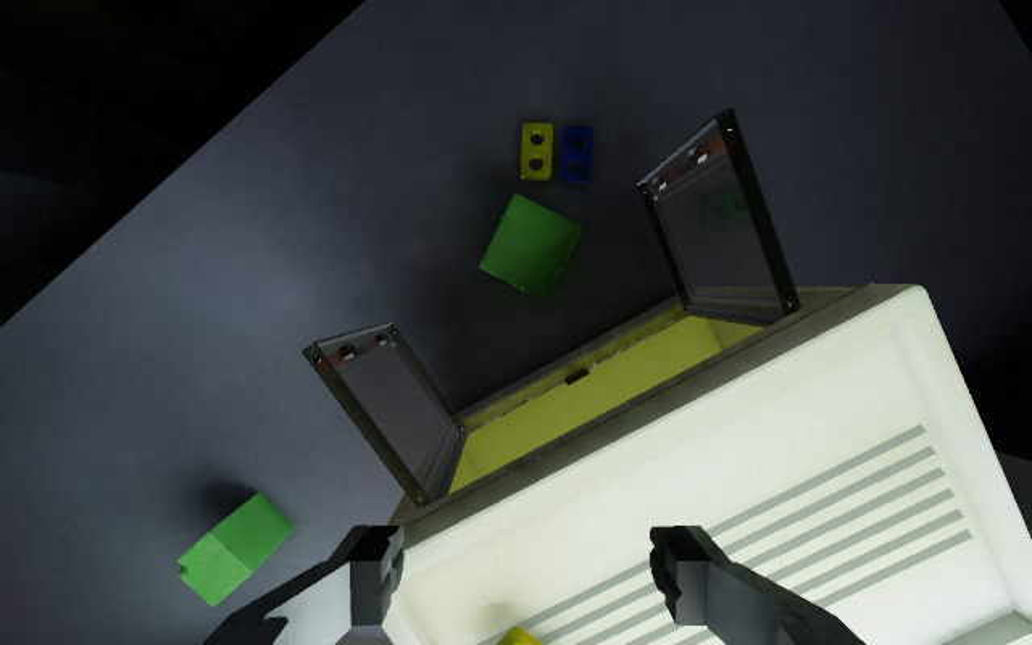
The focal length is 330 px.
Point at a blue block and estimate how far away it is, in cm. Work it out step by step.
Position in the image: (570, 155)
Edges: (574, 183), (578, 126)
Size in pixels = sqrt((578 - 574)^2 + (183 - 126)^2) = 57 px
Actual size: about 4.7 cm
Depth = focal length * actual size / size in pixels = 330 * 4.7 / 57 = 27.2 cm
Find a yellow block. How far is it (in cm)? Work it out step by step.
Position in the image: (544, 150)
Edges: (536, 122), (536, 180)
Size in pixels = 180 - 122 = 58 px
Actual size: about 4.7 cm
Depth = focal length * actual size / size in pixels = 330 * 4.7 / 58 = 26.7 cm
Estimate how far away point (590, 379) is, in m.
0.302
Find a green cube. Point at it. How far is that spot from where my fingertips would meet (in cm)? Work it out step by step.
Where the fingertips would meet: pixel (526, 542), depth: about 10.6 cm
Green cube: pixel (526, 237), depth: about 23.4 cm
Ahead = object depth - fingertip depth = 23.4 - 10.6 = 12.8 cm
Right of the fingertips: about 0.4 cm
Down from the fingertips: about -13.2 cm
Distance = sqrt(ahead^2 + right^2 + down^2) = sqrt(12.8^2 + 0.4^2 + (-13.2)^2) = 18.4 cm
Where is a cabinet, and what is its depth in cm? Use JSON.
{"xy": [749, 302], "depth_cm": 19.6}
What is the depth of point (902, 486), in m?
0.149
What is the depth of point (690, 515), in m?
0.151
